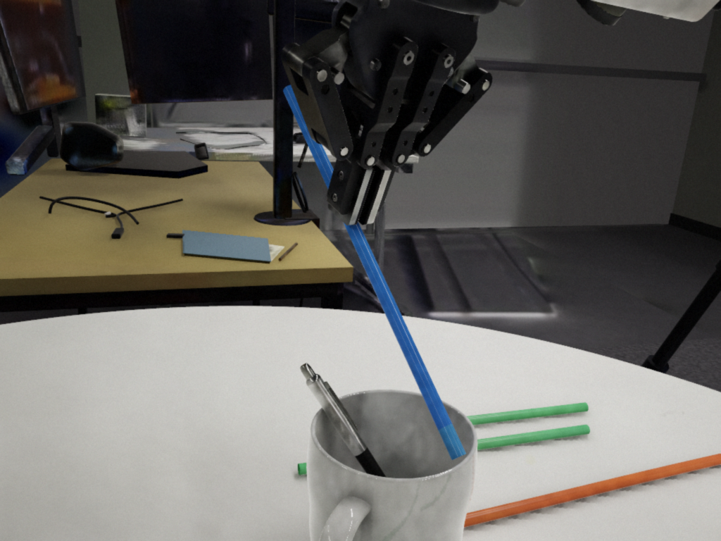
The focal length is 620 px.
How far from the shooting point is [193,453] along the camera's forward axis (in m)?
0.470

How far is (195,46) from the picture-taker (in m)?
1.344

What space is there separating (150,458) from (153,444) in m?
0.018

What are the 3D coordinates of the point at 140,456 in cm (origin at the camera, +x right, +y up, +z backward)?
(-16.4, -13.8, -46.3)

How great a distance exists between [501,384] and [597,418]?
92 mm

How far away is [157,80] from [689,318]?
3.571 feet

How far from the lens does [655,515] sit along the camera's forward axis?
430 millimetres

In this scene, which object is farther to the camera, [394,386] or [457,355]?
[457,355]

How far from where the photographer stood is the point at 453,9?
0.894ft

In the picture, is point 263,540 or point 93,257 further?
point 93,257

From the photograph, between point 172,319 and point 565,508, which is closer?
point 565,508

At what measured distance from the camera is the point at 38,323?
2.233ft

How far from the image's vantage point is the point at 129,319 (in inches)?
27.76

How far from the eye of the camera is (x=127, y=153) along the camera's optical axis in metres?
1.875

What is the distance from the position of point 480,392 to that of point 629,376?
169mm

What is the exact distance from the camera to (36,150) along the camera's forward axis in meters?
1.680

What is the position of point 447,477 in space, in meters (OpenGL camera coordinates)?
(0.042, -0.100, -0.302)

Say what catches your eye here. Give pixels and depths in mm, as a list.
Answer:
- green straw (518,414): 538 mm
- orange straw (500,510): 415 mm
- pen (343,425): 348 mm
- blue straw (406,342): 336 mm
